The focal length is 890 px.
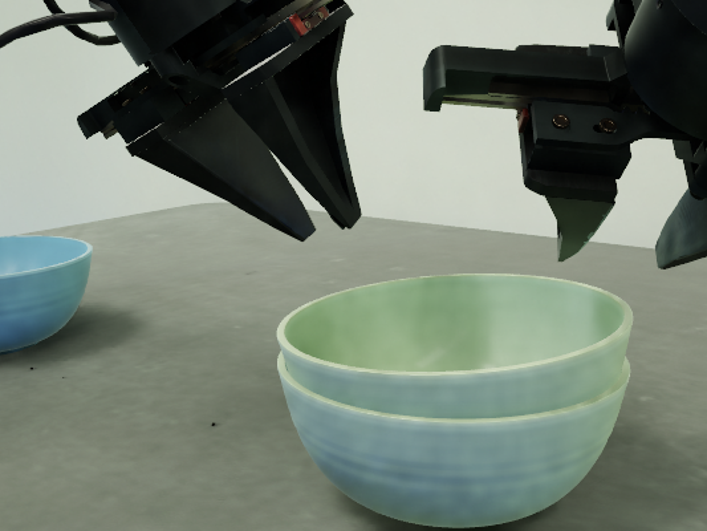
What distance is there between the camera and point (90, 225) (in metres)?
0.978

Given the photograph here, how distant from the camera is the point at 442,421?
28.1cm

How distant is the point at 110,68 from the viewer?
1.242 meters

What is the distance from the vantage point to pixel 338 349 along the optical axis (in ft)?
1.259

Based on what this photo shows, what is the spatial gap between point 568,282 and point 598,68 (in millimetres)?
130

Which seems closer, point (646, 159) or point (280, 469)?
point (280, 469)

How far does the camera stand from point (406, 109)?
0.946m

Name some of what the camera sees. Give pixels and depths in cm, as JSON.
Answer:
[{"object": "blue bowl", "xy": [29, 275], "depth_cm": 50.1}, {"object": "green bowl", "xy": [455, 493], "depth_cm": 29.3}]

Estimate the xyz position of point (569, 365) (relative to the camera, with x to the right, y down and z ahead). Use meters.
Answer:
(0.069, 0.032, 0.285)

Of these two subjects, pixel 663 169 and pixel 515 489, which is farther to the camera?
pixel 663 169

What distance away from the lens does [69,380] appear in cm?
48.8

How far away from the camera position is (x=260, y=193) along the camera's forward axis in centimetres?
37.3

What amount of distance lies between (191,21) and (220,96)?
60mm

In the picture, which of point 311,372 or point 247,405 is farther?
point 247,405

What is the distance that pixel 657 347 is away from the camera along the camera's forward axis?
1.735 feet

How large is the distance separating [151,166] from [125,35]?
0.915 meters

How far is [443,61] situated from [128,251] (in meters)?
0.621

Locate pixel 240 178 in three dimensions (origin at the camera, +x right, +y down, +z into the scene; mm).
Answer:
(-47, -36, 369)
